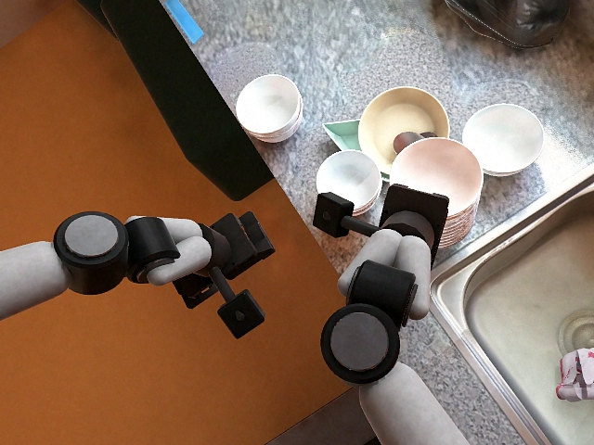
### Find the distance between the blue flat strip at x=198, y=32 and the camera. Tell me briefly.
Depth: 1.032 metres.

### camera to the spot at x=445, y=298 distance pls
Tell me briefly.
I'd estimate 0.771 metres.

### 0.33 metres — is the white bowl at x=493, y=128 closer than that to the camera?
No.

